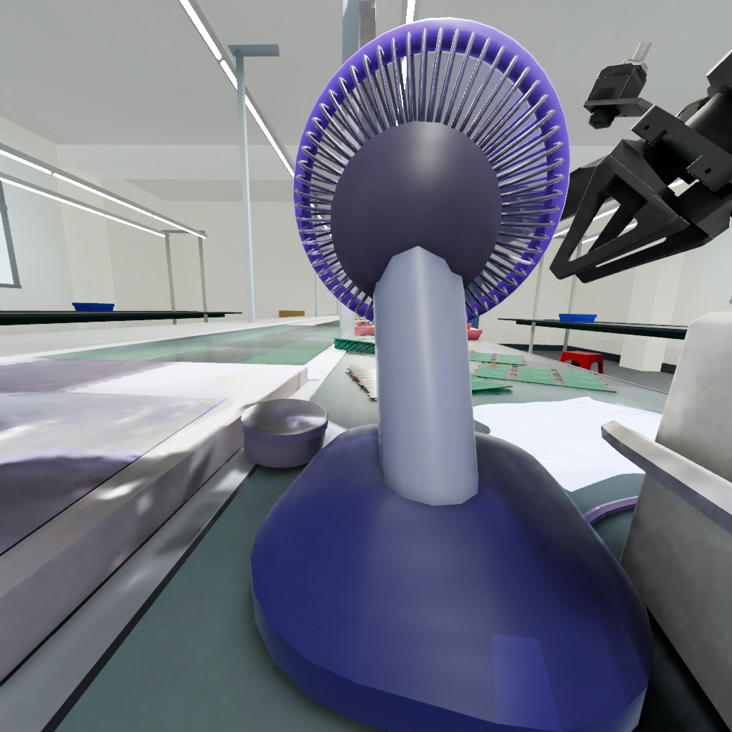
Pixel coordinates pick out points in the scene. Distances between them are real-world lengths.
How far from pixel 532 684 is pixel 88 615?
10.1 centimetres

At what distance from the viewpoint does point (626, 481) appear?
0.482ft

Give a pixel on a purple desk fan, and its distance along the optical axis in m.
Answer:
[419,522], 0.077 m

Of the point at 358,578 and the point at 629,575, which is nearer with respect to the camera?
the point at 358,578

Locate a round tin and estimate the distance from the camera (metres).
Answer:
[304,422], 0.151 metres

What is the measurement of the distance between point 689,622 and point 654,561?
0.044 ft

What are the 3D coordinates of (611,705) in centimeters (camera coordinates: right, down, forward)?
(4.2, 5.8, 5.1)

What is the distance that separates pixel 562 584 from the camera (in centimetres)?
6.4

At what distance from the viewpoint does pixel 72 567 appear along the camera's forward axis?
0.074 metres

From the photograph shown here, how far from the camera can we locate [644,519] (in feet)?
0.269

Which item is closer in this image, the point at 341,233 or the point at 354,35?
the point at 341,233

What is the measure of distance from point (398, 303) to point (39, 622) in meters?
0.116

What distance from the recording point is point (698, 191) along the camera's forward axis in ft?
0.597

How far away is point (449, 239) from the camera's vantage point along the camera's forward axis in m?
0.089

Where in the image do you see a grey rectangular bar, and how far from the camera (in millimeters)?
[700, 492], 50 millimeters

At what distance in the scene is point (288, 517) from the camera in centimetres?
8.5

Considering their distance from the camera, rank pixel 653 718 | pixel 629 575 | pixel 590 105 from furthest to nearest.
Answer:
pixel 590 105 > pixel 629 575 > pixel 653 718

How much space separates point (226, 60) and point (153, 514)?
81.88 inches

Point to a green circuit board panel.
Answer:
(524,374)

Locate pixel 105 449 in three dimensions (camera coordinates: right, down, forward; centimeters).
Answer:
(-10.0, 3.2, 11.5)

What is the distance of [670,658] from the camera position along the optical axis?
0.071 m
